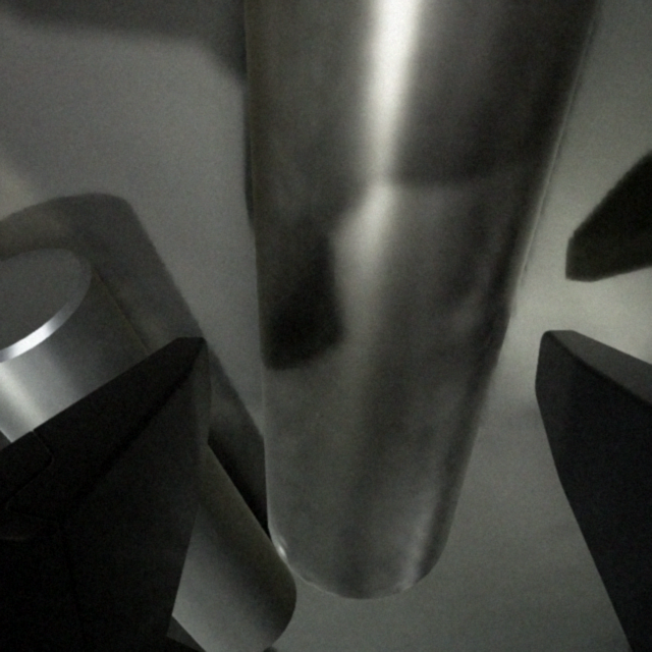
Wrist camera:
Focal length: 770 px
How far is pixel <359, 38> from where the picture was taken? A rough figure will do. 6 cm.
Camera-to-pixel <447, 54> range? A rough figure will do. 6 cm.
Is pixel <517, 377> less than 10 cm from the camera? No.
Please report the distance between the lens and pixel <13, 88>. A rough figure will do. 11 cm.
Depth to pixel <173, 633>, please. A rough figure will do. 24 cm.
